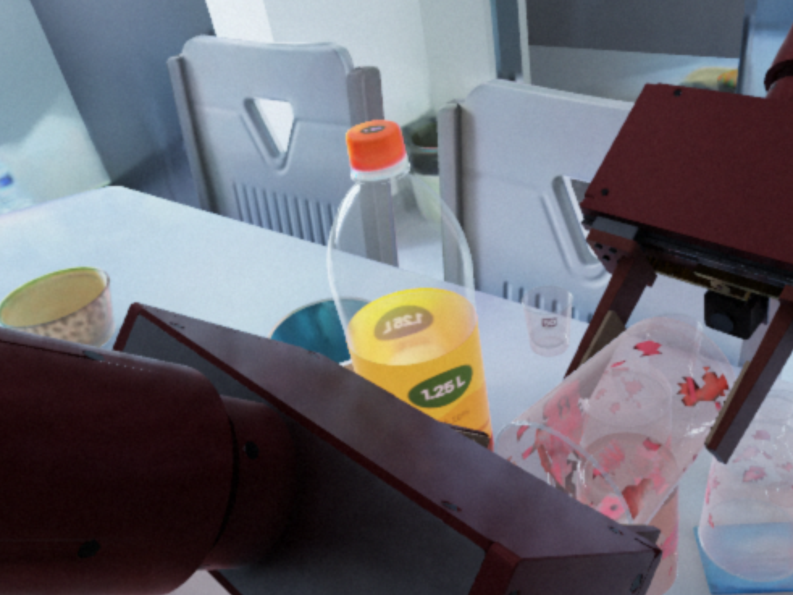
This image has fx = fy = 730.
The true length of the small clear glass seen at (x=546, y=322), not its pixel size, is 0.07 m.
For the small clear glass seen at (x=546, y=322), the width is 0.04 m.
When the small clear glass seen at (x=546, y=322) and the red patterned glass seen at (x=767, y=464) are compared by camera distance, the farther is the small clear glass.
